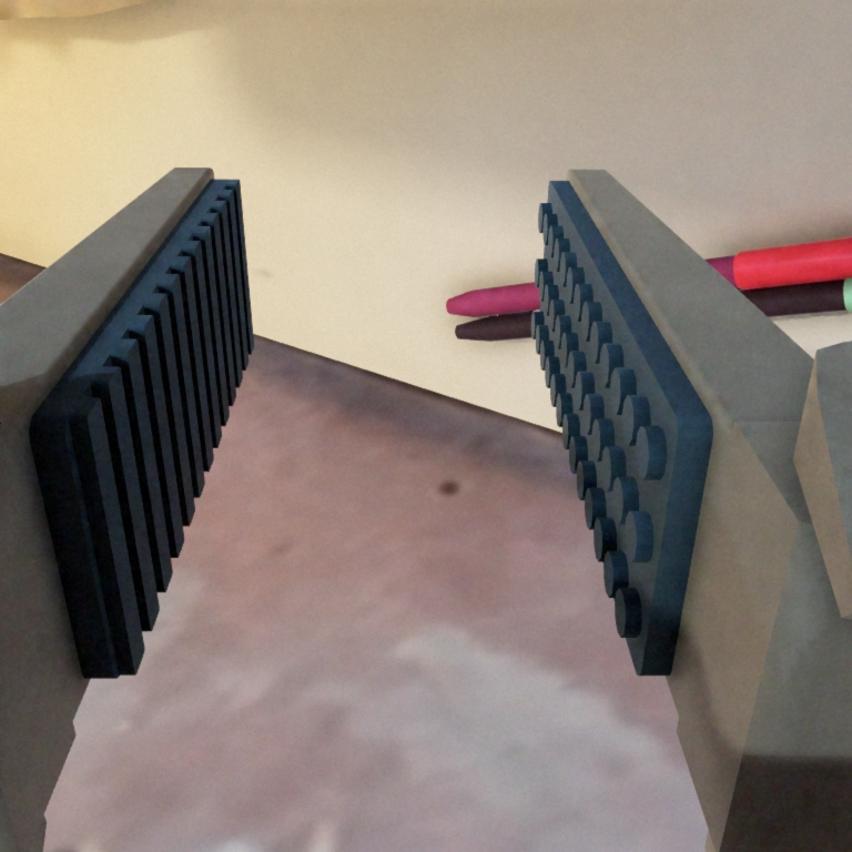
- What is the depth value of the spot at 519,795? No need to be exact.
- 21 centimetres
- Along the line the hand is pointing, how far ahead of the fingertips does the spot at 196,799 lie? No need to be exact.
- 4 centimetres
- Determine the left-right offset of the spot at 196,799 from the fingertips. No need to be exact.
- 5 centimetres left
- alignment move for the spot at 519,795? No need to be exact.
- 3 centimetres right and 14 centimetres down
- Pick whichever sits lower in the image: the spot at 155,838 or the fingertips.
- The spot at 155,838
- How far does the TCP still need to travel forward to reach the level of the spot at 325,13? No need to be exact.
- 21 centimetres
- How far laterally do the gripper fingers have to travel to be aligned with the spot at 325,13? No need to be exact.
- 2 centimetres left
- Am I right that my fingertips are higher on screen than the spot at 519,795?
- Yes
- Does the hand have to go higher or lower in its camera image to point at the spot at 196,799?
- Down
